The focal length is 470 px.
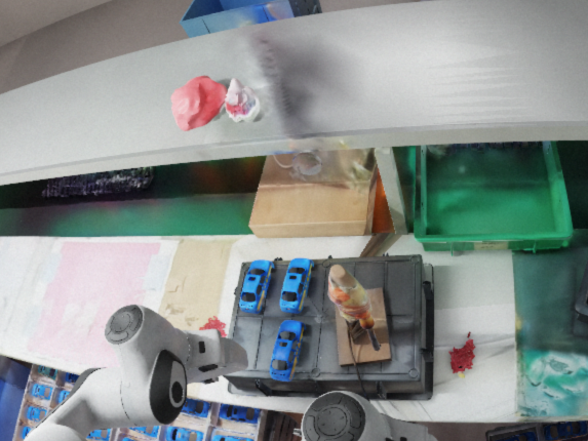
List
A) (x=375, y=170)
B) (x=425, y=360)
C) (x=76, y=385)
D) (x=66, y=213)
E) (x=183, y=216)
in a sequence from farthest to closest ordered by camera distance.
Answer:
(x=66, y=213)
(x=183, y=216)
(x=375, y=170)
(x=425, y=360)
(x=76, y=385)

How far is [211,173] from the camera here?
1.436 m

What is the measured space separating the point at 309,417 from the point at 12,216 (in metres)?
1.708

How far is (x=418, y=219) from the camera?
1.018 m

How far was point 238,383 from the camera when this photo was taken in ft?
3.205

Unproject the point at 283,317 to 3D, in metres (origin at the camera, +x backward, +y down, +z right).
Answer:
(-0.987, 0.204, -0.023)

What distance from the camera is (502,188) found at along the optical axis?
1081 mm

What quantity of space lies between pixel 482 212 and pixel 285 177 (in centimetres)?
51.0

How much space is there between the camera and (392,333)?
892 millimetres

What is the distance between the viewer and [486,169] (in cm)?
112.4

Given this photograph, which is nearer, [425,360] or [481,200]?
[425,360]

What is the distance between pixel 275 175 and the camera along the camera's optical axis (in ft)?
4.125

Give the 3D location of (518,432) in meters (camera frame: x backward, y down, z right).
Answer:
(-1.095, 0.578, 0.601)

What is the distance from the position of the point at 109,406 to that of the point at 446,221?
82.9cm

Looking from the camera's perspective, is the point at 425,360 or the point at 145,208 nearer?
the point at 425,360

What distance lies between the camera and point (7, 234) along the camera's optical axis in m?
1.653

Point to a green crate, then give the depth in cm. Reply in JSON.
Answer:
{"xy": [533, 192], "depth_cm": 104.7}

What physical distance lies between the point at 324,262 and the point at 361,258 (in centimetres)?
8.2
